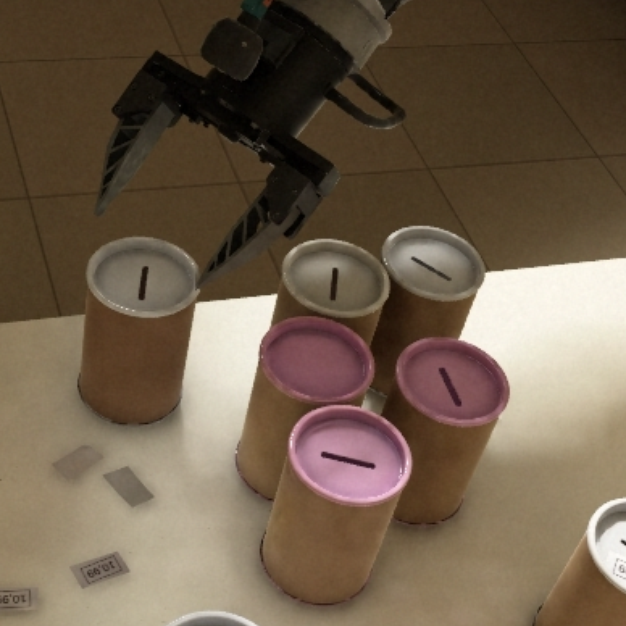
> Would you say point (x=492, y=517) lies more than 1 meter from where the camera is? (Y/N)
N
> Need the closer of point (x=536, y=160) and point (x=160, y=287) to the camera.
point (x=160, y=287)
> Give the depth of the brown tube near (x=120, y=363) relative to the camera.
0.791 meters
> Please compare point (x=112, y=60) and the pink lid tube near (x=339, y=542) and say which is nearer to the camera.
the pink lid tube near (x=339, y=542)
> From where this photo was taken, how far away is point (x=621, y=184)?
2.467 meters
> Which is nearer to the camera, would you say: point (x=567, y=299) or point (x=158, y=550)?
point (x=158, y=550)
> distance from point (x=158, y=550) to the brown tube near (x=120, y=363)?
0.121 meters
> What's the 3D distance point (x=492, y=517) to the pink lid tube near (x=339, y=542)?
0.162 meters
